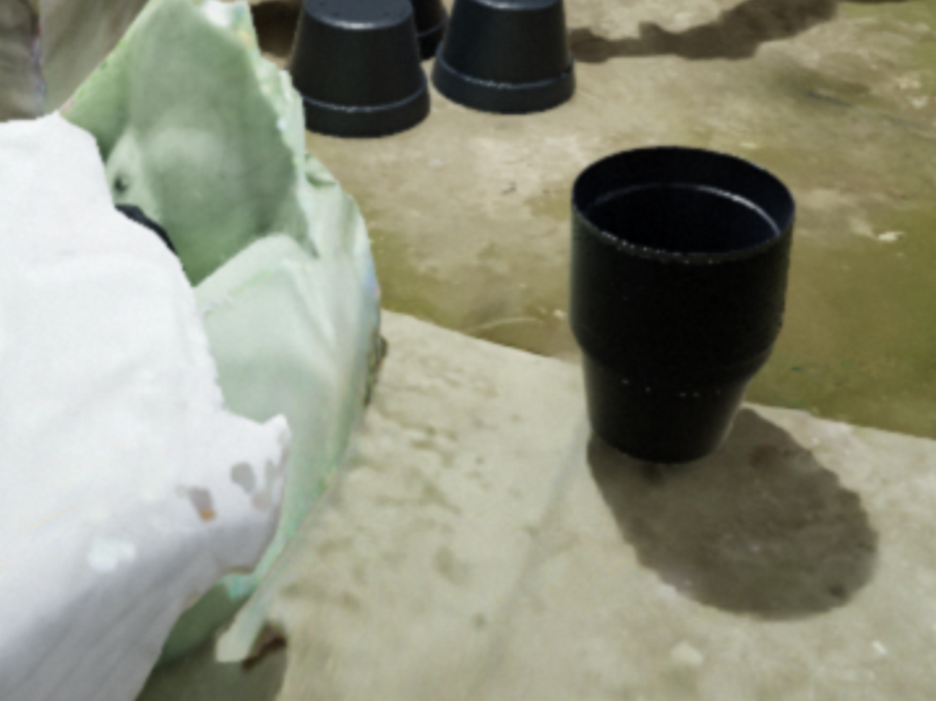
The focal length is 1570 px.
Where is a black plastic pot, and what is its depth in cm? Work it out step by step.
Pixel: (337, 87)
Edges: (289, 61), (419, 61)
Apparent size = 419 - 289 = 130 px
Actual size ≈ 18.2 cm
Depth = focal length * actual size / apparent size = 1570 * 18.2 / 130 = 219.8 cm
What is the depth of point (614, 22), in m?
2.613
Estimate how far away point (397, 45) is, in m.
2.182
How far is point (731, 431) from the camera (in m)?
1.696
